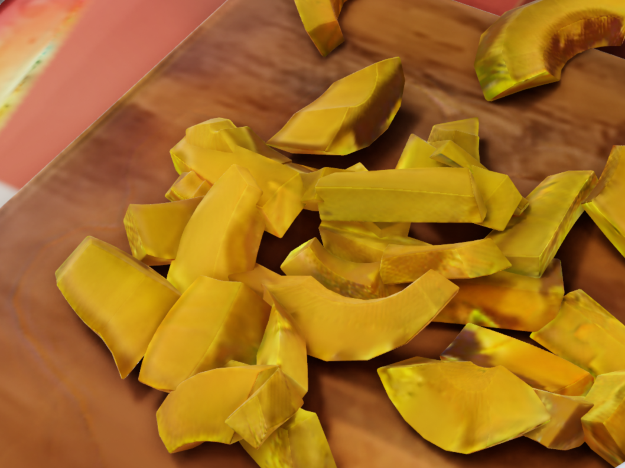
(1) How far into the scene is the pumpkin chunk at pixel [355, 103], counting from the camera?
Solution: About 420 mm from the camera.
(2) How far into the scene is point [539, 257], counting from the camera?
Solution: About 370 mm from the camera.
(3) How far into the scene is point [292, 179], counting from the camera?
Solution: About 388 mm from the camera.
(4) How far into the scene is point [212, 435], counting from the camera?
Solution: About 337 mm from the camera.
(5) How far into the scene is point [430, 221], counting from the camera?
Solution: About 381 mm from the camera.
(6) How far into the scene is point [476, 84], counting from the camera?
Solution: About 460 mm from the camera.
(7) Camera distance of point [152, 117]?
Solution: Roughly 459 mm.
